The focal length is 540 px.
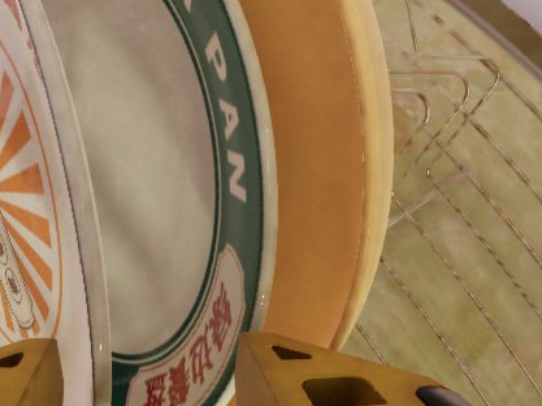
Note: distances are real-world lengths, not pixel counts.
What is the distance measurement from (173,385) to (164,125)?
6.7cm

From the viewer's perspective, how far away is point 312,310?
13.4 cm

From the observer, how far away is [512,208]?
324 millimetres

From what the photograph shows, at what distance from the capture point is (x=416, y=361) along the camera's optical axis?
9.95 inches

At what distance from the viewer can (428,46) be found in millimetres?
398

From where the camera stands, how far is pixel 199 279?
0.420 ft

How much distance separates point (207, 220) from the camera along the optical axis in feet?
0.40

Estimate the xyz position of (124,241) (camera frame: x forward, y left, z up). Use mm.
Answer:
(155, 43, -11)

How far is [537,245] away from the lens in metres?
0.31

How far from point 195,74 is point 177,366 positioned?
0.242 ft

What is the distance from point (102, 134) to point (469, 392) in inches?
8.36

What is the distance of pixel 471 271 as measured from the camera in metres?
0.29

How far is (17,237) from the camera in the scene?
130 millimetres

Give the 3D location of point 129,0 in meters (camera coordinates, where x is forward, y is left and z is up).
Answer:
(0.127, 0.034, 0.052)

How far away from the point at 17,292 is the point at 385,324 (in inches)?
7.04

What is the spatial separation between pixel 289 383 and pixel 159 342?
0.08 metres

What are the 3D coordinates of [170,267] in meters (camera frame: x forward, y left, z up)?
(0.139, 0.026, -0.017)
